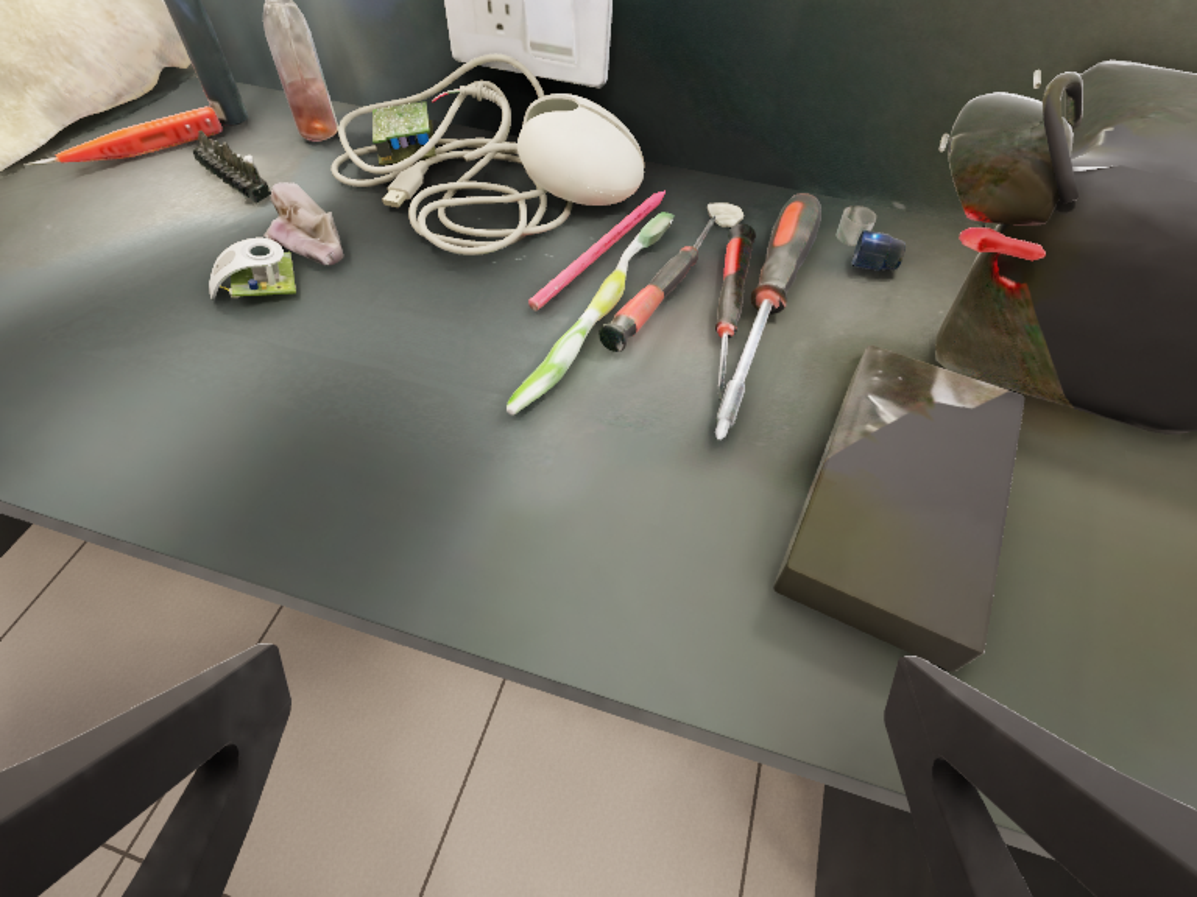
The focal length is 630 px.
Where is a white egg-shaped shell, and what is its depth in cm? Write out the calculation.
Position in the image: (574, 151)
Edge pixels: (523, 123), (640, 182)
Size in pixels = √((640 - 523)² + (182 - 123)²) = 131 px
True size ≈ 8.6 cm
Depth = focal length · true size / size in pixels = 630 · 8.6 / 131 = 41.4 cm
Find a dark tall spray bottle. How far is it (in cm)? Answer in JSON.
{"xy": [200, 33], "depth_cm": 46.7}
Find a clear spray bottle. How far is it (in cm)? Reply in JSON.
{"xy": [289, 56], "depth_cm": 45.4}
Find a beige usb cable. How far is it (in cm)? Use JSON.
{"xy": [401, 175], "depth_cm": 46.3}
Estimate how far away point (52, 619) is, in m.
1.036
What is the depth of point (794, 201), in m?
0.418
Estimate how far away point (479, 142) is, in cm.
49.0
